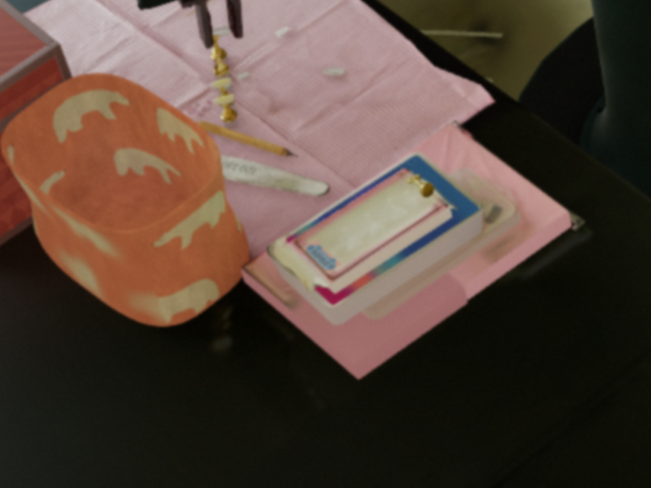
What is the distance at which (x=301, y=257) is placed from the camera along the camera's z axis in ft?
9.242

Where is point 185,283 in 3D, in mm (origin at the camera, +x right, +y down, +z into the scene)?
(-120, 34, 2864)

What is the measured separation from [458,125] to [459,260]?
183 millimetres

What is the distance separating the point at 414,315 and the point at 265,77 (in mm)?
374

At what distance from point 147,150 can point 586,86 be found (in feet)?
2.730

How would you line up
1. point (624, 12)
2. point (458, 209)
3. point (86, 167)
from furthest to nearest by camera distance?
point (624, 12) > point (86, 167) > point (458, 209)

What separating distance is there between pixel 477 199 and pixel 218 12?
0.414m

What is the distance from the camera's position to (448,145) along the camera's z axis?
295.4cm

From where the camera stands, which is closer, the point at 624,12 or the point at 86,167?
the point at 86,167

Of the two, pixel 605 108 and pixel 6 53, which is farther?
pixel 605 108

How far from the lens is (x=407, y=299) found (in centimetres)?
283.2

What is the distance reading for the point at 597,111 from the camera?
364.3 cm

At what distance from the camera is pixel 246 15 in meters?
3.162

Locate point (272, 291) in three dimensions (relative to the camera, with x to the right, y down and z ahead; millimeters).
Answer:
(-45, 40, 2873)

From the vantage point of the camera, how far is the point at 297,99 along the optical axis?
10.056 ft

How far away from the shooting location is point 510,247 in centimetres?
285.1

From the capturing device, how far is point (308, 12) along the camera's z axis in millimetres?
3147
